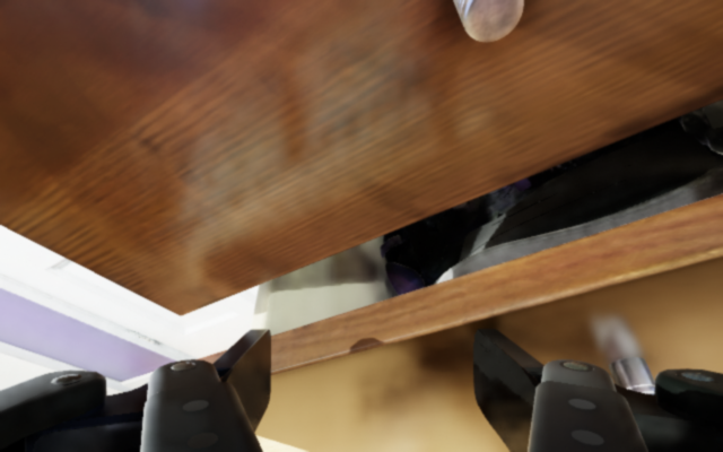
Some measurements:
Aligning the claw with the surface at 676,180 in the end effector's frame takes 6.3 in to the right and 2.6 in up.
The alignment correction needed for the surface at 202,194 in the gripper's own frame is 2.2 in to the left and 2.1 in up.
In this image, the depth of the surface at 342,445 is roughly 9.0 in.
In its own frame, the gripper should go toward the surface at 342,445 by 0.6 in to the left and 3.2 in down.
The fingertips would draw even with the surface at 202,194 after a forward move of 0.3 in.
The camera sees the surface at 676,180 at a depth of 8.3 in.
